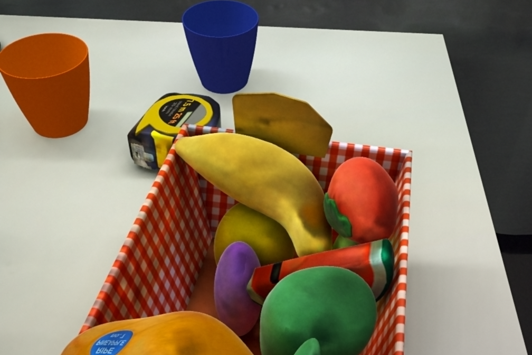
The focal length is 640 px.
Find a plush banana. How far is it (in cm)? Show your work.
Pixel: (302, 208)
Endpoints: (209, 133), (331, 235)
Apparent size = sqrt((331 - 209)**2 + (235 - 133)**2) = 159 px
Physical size ~ 11.2 cm
Distance = focal length * physical size / apparent size = 640 * 11.2 / 159 = 45.1 cm
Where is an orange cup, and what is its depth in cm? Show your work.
Pixel: (40, 89)
Endpoints: (44, 33), (44, 136)
Apparent size = 136 - 33 = 103 px
Physical size ~ 9.9 cm
Distance = focal length * physical size / apparent size = 640 * 9.9 / 103 = 61.5 cm
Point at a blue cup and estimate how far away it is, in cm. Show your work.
Pixel: (216, 59)
Endpoints: (220, 0), (220, 94)
Apparent size = 94 - 0 = 94 px
Physical size ~ 10.1 cm
Distance = focal length * physical size / apparent size = 640 * 10.1 / 94 = 68.8 cm
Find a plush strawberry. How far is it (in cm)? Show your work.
Pixel: (356, 218)
Endpoints: (348, 239), (378, 164)
Apparent size = sqrt((378 - 348)**2 + (239 - 164)**2) = 81 px
Physical size ~ 5.2 cm
Distance = focal length * physical size / apparent size = 640 * 5.2 / 81 = 41.1 cm
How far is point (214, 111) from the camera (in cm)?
59.7
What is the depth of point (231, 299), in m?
0.422
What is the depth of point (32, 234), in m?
0.526
